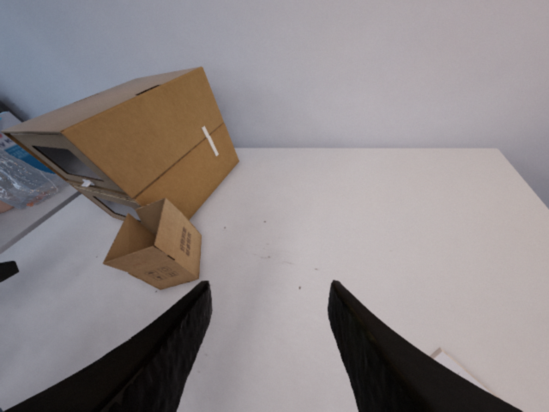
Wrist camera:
From where this photo was taken, how far away is the spot at x=92, y=245 (centimetres)? Answer in a sentence. -> In this image, the depth of the spot at x=92, y=245 is roughly 50.6 centimeters.
How far away from the viewer does the brown cardboard box at x=119, y=142 sit (centimetres)? Answer in a sentence. -> The depth of the brown cardboard box at x=119, y=142 is 32.8 centimeters.
How far away from the viewer does the spot at x=473, y=282 sit (centimetres)? Answer in a sentence. -> The photo places the spot at x=473, y=282 at a depth of 28.3 centimeters.
From where this photo was taken, how far away is the spot at x=430, y=260 (centimetres)? Answer in a sentence. -> Seen from the camera, the spot at x=430, y=260 lies at a depth of 31.6 centimeters.
In the actual world, the brown cardboard box at x=119, y=142 is how far from the spot at x=417, y=252 (centimetres)? Answer in a sentence. -> The Euclidean distance from the brown cardboard box at x=119, y=142 to the spot at x=417, y=252 measures 57.4 centimeters.
Which object lies further away from the lens, the spot at x=252, y=87 or the spot at x=417, y=252? Answer in a sentence. -> Of the spot at x=252, y=87 and the spot at x=417, y=252, the one farther from the camera is the spot at x=252, y=87.
